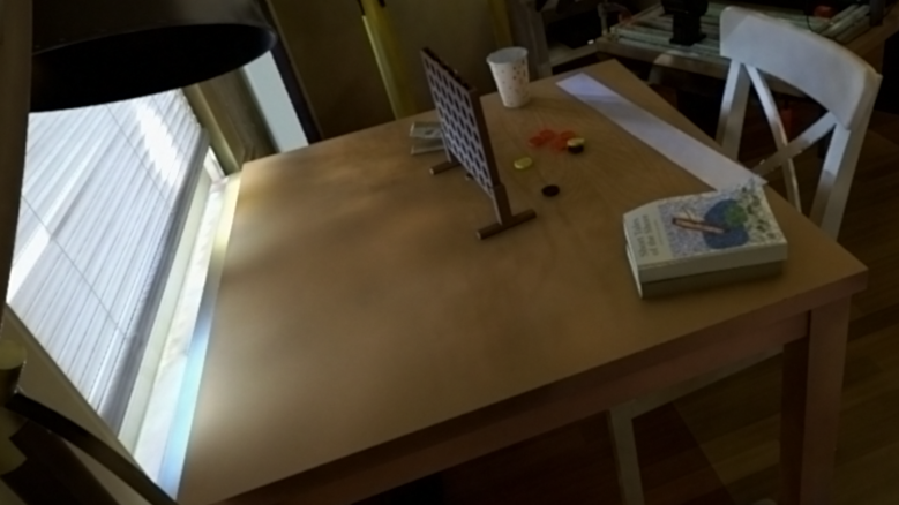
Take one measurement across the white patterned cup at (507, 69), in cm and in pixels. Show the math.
Actual size ≈ 13.1 cm
Edges: (506, 48), (510, 106)
Apparent size = √((510 - 506)² + (106 - 48)²) = 58 px
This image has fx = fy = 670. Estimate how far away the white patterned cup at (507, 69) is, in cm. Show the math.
Depth = focal length · actual size / apparent size = 670 · 13.1 / 58 = 151.3 cm
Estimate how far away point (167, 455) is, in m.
0.873
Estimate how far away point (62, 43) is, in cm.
38.3
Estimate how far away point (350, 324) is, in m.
0.968
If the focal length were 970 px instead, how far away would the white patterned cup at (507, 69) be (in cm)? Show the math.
Depth = focal length · actual size / apparent size = 970 · 13.1 / 58 = 219.1 cm
